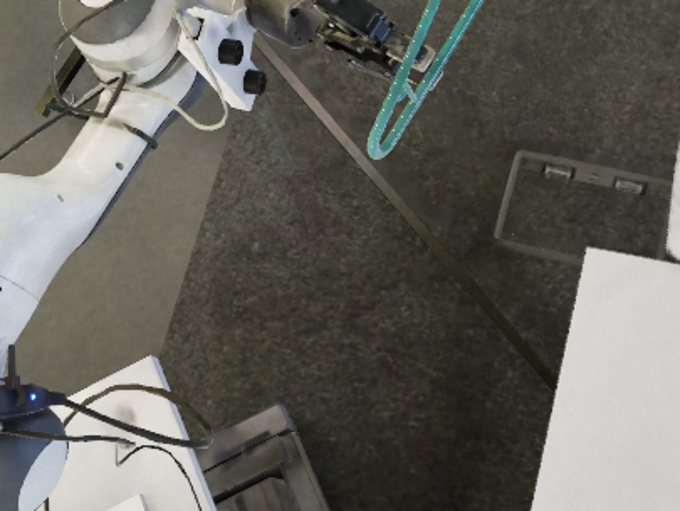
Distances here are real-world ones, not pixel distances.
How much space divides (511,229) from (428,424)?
431 millimetres

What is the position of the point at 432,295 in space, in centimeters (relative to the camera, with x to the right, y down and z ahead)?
(19.1, 8.1, 233.7)

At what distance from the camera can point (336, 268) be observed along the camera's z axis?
2402 millimetres

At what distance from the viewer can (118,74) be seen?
1.031 metres

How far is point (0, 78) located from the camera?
272.1 centimetres

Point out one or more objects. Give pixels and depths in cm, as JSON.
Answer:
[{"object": "green coat hanger", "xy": [474, 5], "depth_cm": 95.8}]

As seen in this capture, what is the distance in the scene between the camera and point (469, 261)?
233.5 centimetres

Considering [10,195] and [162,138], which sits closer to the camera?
[10,195]

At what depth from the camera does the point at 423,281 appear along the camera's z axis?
2.348 m

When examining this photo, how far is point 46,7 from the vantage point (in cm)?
273.9

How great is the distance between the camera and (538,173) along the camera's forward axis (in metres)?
2.343

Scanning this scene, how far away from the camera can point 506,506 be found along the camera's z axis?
2200mm

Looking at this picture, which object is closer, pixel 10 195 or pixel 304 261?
pixel 10 195

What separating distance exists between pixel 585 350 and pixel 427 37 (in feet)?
3.785

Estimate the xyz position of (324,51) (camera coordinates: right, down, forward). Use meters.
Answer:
(-0.033, -0.455, 2.531)

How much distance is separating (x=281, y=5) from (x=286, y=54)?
1.605 m

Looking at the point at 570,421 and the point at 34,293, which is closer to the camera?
the point at 34,293

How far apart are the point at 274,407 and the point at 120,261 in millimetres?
569
